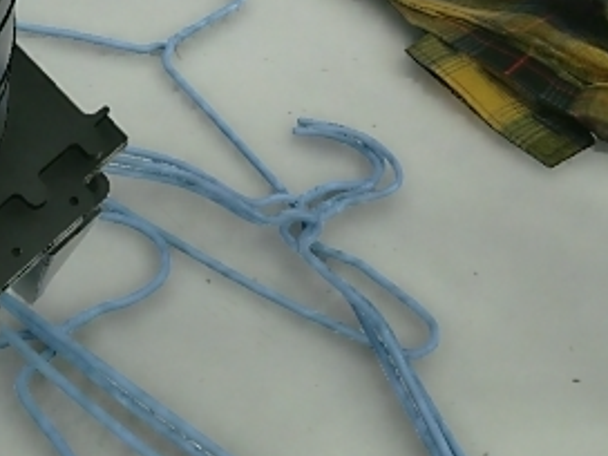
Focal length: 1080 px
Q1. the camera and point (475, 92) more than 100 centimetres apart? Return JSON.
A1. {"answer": false}

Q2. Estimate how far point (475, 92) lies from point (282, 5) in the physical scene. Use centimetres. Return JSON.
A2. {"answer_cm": 12.8}

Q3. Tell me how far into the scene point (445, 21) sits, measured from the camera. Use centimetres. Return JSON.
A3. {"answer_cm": 64.4}

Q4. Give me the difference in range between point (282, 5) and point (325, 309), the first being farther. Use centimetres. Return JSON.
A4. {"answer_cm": 18.3}

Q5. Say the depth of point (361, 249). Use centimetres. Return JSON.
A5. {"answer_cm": 49.7}

